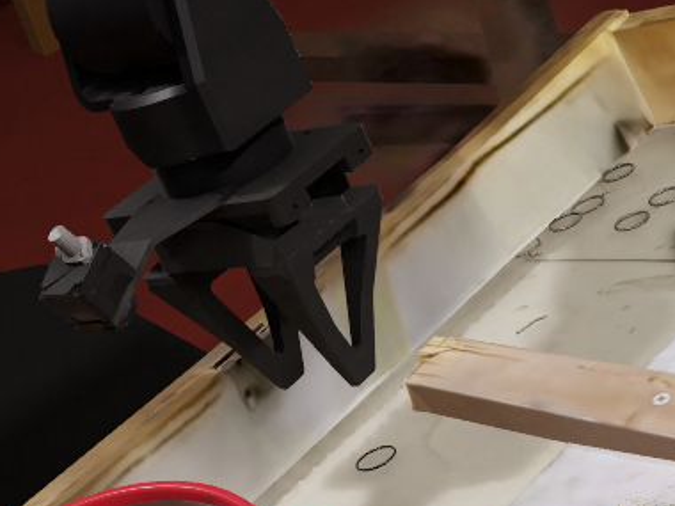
How far is point [398, 435] from where the picture was taken?
A: 236 inches
B: 41 inches
C: 74 inches
D: 132 inches
=> B
How far is the wooden block at [501, 389] from where the picture was taken?
A: 31 inches
B: 111 inches
C: 16 inches
D: 58 inches
=> A
How far is point [311, 409] from where the picture was taken?
A: 27 inches
B: 104 inches
C: 42 inches
D: 66 inches
=> C
How far is point [153, 110] from where the picture was taken?
A: 22 inches
B: 37 inches
=> B
